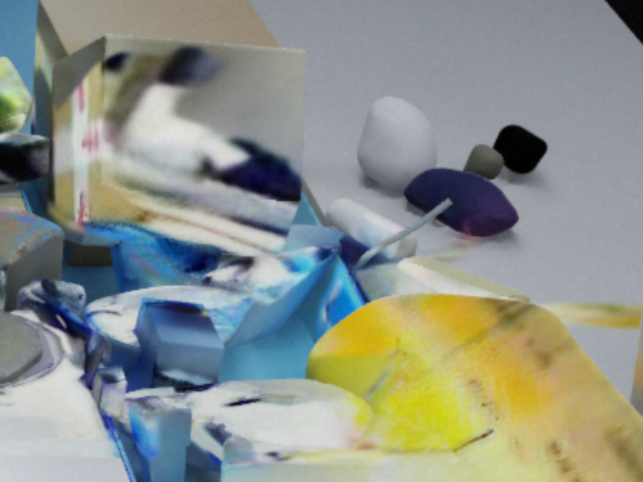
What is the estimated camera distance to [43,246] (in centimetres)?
383.8

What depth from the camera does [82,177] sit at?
397.4 cm

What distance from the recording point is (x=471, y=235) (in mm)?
4136

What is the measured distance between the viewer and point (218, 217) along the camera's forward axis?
3978 mm

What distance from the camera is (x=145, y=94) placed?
3.933 metres

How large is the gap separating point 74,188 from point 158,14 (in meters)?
0.406

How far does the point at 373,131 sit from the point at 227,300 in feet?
1.193

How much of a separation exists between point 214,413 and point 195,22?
2.581 ft

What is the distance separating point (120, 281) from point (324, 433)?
0.450 metres

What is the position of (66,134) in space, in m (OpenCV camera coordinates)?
(-0.275, -0.115, 4.031)

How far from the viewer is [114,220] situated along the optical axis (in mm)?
3954

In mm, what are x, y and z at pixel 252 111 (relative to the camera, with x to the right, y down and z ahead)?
(-73, -138, 3968)

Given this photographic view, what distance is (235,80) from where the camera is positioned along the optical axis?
3.963 meters

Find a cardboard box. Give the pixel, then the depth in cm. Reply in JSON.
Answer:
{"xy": [126, 123], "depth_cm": 392.6}

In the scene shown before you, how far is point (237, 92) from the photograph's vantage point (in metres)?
3.963
